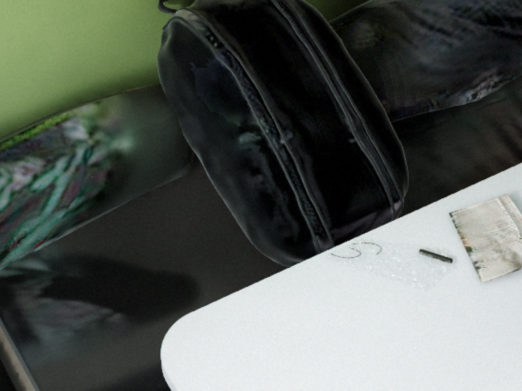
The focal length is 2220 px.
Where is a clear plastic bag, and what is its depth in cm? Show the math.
Position in the image: (425, 264)
Opposite edges: (329, 252), (449, 272)
Size in pixels = √((449 − 329)² + (272 − 252)²) = 122 px
True size ≈ 21.9 cm
Depth = focal length × true size ÷ size in pixels = 2220 × 21.9 ÷ 122 = 398.5 cm
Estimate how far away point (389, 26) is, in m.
4.422
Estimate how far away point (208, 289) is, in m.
4.244
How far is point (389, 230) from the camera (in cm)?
405.8
